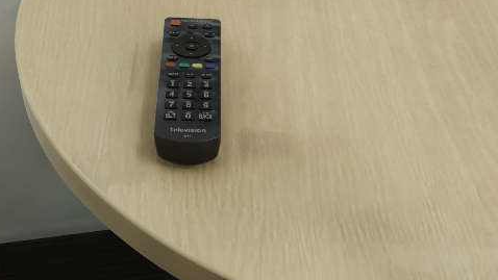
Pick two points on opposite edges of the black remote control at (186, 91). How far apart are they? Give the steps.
Actual span ≈ 4.6 cm
Endpoints: (157, 91), (220, 91)
Span in the image = 220 - 157 = 63 px
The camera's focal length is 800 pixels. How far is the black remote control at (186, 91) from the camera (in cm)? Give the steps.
Depth = focal length * actual span / span in the image = 800 * 4.6 / 63 = 58.4 cm
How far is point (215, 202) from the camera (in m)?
0.537
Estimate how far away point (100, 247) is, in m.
1.409
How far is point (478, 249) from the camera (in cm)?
52.3
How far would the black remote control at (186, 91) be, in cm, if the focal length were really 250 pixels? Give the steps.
Depth = focal length * actual span / span in the image = 250 * 4.6 / 63 = 18.3 cm
